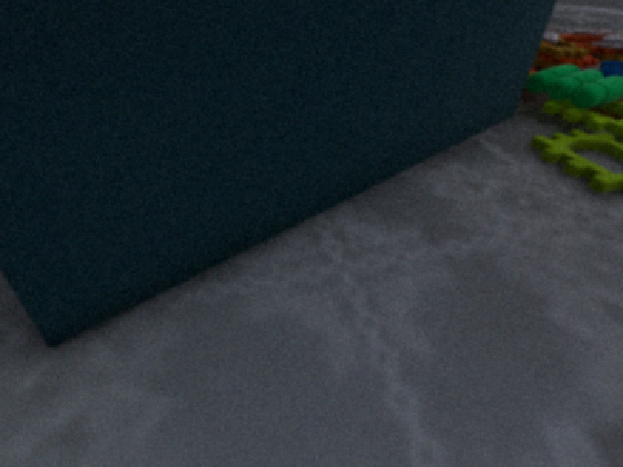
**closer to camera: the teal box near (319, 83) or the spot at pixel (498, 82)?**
teal box near (319, 83)

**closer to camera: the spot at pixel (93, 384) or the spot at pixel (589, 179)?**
spot at pixel (93, 384)

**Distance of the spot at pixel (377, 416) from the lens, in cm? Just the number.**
10.1

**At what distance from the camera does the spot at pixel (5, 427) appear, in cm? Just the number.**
9.3

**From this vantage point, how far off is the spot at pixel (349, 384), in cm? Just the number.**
10.6

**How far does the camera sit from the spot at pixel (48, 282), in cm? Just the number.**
9.2

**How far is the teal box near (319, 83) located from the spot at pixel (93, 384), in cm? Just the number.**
11.0

